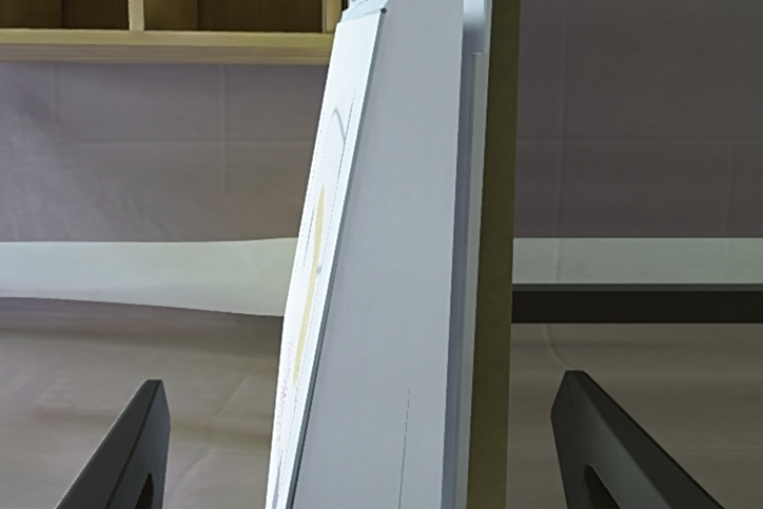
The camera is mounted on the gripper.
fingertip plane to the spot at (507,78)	2.9 inches.
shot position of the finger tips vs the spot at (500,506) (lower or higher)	Higher.
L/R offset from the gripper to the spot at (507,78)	Right by 1.6 inches.
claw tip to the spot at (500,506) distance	3.4 inches.
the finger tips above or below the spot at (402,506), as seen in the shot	Above.
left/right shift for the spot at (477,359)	Right by 1.4 inches.
